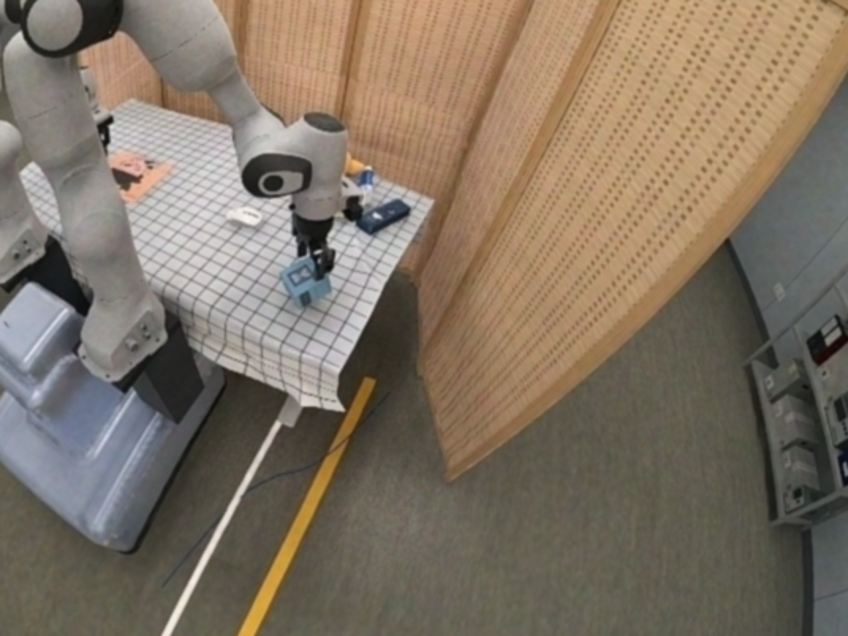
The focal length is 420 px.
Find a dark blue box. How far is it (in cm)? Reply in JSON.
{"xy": [397, 209], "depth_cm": 117.0}
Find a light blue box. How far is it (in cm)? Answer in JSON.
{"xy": [302, 295], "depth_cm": 84.9}
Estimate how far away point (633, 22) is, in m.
0.585
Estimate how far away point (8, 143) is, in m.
0.557
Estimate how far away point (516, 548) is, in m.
1.322
